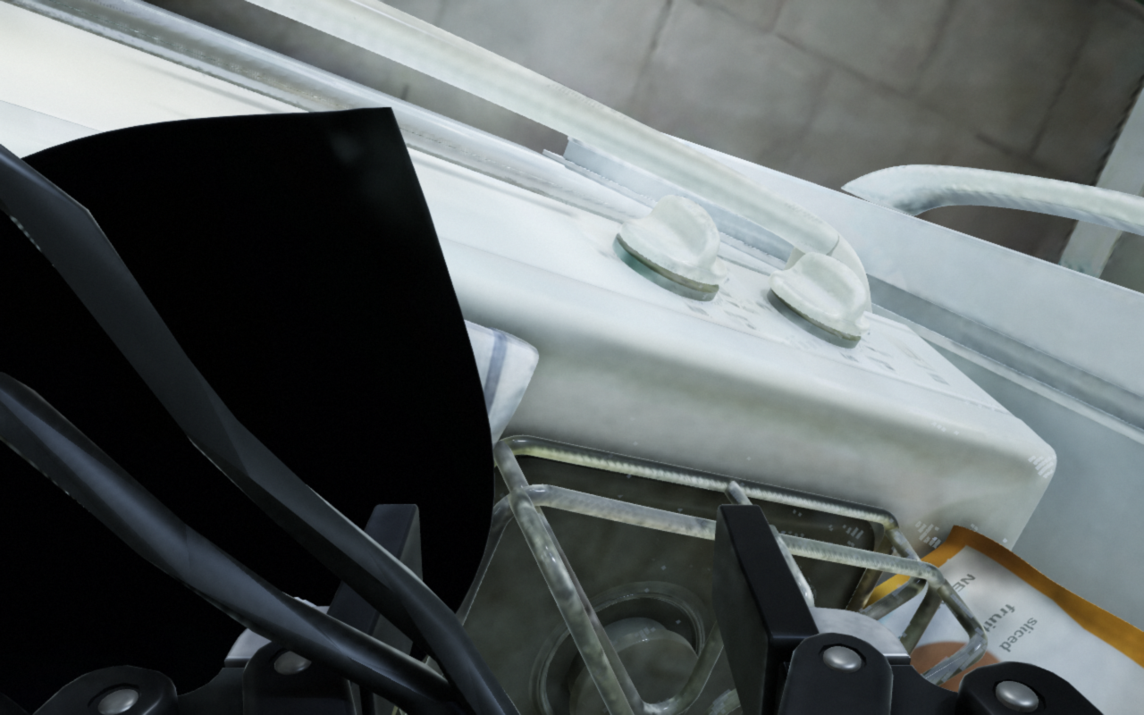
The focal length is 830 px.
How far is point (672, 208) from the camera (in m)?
0.36
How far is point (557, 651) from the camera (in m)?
0.36
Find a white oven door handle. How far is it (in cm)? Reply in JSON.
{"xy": [722, 183], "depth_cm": 43.6}
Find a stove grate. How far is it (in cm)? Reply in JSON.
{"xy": [593, 506], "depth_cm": 27.6}
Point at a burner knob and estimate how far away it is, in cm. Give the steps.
Location: (827, 284)
Edges: (787, 269), (869, 331)
Apparent size = sqrt((869 - 787)**2 + (331 - 269)**2) = 103 px
Actual size ~ 5.1 cm
Distance = focal length * actual size / apparent size = 830 * 5.1 / 103 = 41.1 cm
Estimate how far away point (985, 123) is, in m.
1.48
